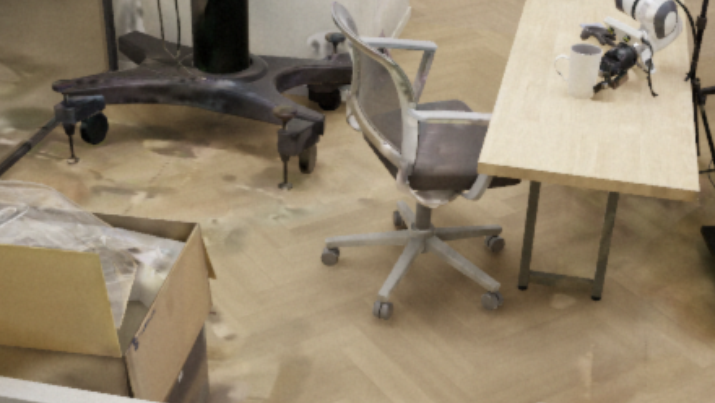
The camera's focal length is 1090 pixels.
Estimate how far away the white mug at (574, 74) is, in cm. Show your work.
True size ≈ 13.9 cm
Opposite edges: (570, 95), (581, 44)
Apparent size = √((581 − 570)² + (95 − 44)²) = 52 px
Distance = focal length × true size ÷ apparent size = 1090 × 13.9 ÷ 52 = 291.4 cm
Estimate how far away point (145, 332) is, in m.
2.217
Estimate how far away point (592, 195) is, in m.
3.872
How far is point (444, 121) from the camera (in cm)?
278.9
